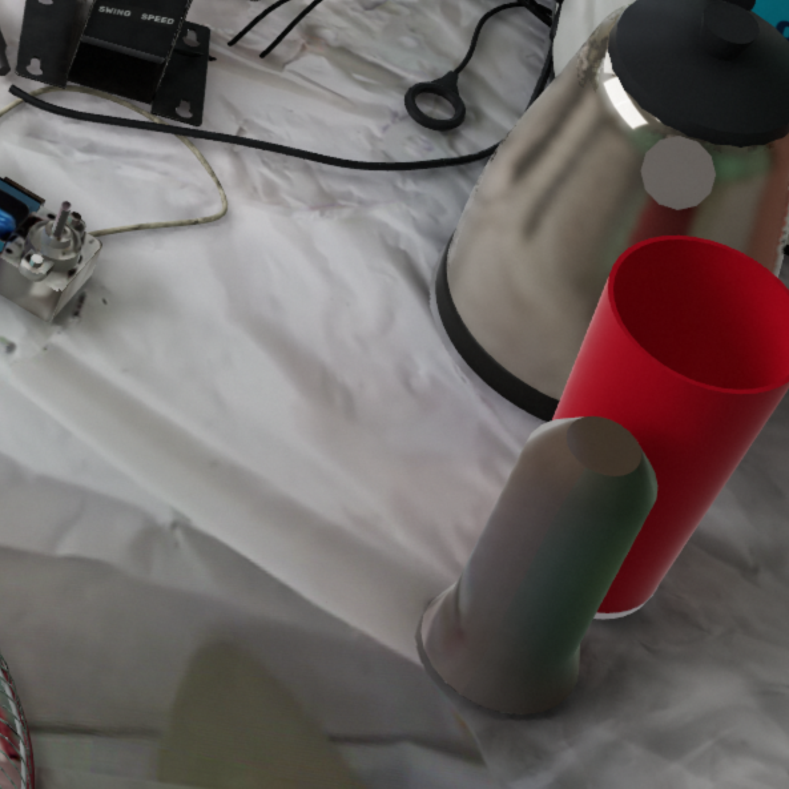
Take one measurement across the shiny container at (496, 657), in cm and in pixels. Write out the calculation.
Real size ≈ 7.1 cm
Edge pixels: (484, 526), (604, 597)
Size in pixels = √((604 − 484)² + (597 − 526)²) = 139 px
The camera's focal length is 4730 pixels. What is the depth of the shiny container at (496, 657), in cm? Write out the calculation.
Distance from the camera = focal length × real size / size in pixels = 4730 × 7.1 / 139 = 241.6 cm
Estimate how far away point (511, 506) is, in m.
2.415
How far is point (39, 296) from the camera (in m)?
2.591
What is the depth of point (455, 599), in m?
2.479
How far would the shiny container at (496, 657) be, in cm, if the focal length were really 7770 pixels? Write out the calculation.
Distance from the camera = focal length × real size / size in pixels = 7770 × 7.1 / 139 = 396.9 cm
